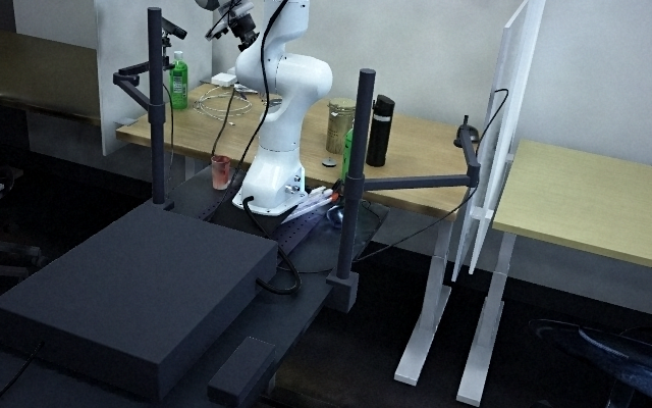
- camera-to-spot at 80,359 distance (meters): 1.3
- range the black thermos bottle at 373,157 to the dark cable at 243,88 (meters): 0.8
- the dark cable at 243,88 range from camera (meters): 2.7
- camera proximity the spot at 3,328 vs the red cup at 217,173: spot at 3,328
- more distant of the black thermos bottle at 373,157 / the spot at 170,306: black thermos bottle at 373,157
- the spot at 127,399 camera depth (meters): 1.2
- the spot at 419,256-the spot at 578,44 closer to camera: spot at 578,44
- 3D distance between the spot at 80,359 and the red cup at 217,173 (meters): 0.8
